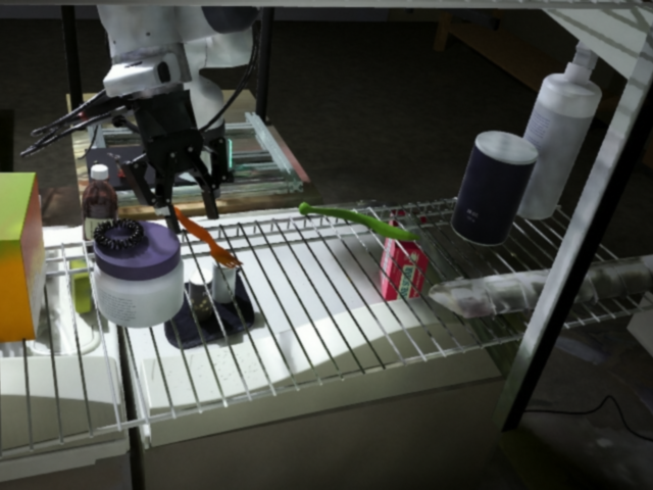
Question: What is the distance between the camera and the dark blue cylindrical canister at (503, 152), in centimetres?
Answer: 85.1 centimetres

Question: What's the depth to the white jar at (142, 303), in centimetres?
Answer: 66.9 centimetres

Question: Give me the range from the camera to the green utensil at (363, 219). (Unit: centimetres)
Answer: 90.7 centimetres

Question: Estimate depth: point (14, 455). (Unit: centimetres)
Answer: 88.3 centimetres

